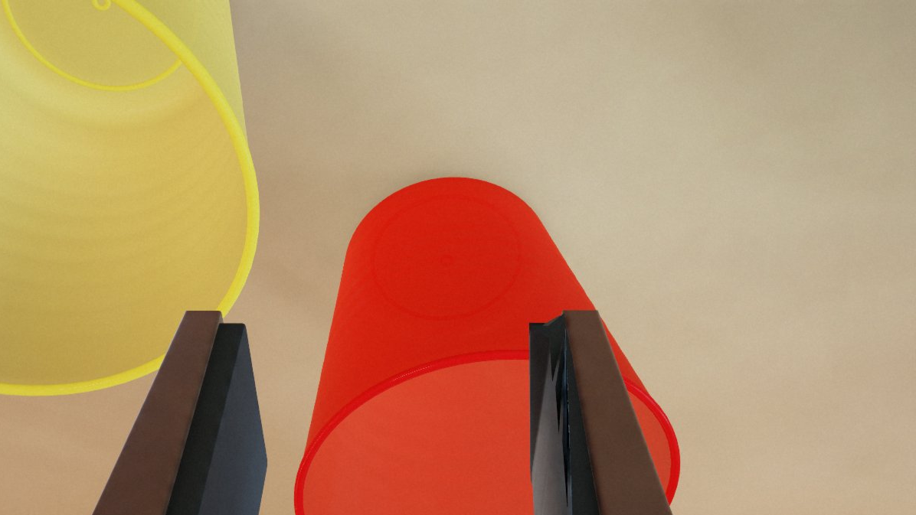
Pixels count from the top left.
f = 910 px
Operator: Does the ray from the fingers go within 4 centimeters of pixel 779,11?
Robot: no
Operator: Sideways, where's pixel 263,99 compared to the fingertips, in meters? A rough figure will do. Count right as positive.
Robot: -0.03
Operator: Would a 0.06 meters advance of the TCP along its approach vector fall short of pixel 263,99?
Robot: yes
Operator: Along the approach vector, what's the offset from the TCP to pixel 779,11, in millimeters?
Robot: 119
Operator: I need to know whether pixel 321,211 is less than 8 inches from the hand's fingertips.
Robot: yes
